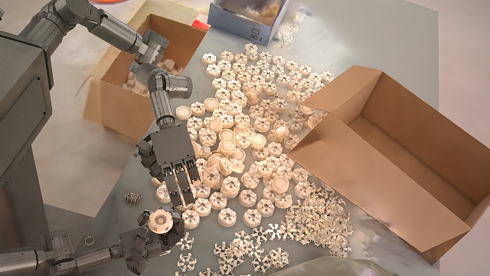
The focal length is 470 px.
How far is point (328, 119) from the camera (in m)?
1.70
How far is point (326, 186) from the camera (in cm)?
181.7
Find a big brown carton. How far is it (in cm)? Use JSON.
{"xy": [432, 156], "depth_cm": 197.1}
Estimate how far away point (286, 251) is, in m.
1.58
